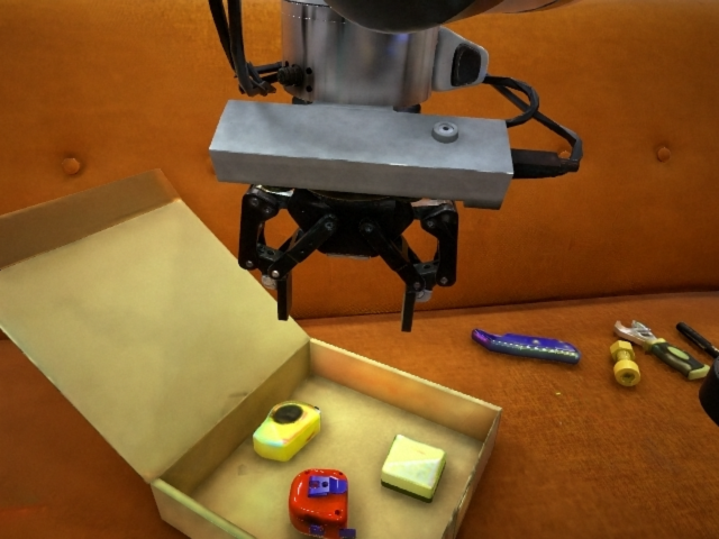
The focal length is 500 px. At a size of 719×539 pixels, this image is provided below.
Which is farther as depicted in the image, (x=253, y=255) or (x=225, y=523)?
(x=225, y=523)

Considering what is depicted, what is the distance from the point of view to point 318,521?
426 mm

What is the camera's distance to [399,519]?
1.508ft

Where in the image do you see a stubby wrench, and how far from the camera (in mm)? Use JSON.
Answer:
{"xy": [645, 335], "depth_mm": 708}

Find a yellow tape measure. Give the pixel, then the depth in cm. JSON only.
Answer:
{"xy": [276, 440], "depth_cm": 50.4}

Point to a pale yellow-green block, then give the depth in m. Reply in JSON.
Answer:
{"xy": [409, 472], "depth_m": 0.479}

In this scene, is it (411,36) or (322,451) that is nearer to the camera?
(411,36)

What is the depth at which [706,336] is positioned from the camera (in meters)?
0.73

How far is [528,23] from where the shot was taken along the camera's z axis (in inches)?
30.45

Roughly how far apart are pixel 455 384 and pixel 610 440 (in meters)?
0.18

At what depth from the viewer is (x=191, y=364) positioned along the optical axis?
513mm

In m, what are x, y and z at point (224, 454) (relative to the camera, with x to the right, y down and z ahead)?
(-0.138, 0.188, 0.511)

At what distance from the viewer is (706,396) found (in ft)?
0.69

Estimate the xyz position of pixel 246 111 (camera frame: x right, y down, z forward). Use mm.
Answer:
(-52, -73, 232)

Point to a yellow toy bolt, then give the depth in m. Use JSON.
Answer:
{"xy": [631, 376], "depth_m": 0.631}

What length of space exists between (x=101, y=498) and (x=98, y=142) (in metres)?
0.45

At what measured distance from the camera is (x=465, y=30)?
29.94 inches

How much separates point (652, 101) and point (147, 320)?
797 mm

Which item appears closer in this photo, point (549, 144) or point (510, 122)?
point (510, 122)

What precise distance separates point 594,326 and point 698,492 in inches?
11.55

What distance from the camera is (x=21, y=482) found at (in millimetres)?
490

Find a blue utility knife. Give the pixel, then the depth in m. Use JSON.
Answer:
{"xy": [566, 356], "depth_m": 0.660}
